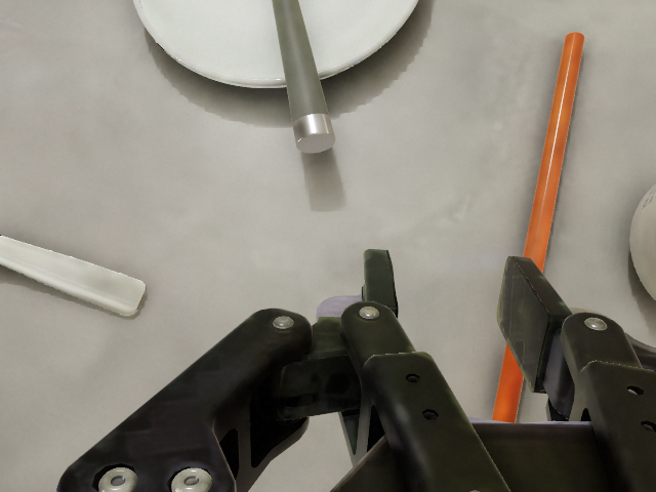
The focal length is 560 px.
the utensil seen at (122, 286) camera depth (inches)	9.1
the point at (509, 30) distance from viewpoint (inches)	10.2
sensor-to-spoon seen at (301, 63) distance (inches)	9.1
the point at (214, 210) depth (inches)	9.5
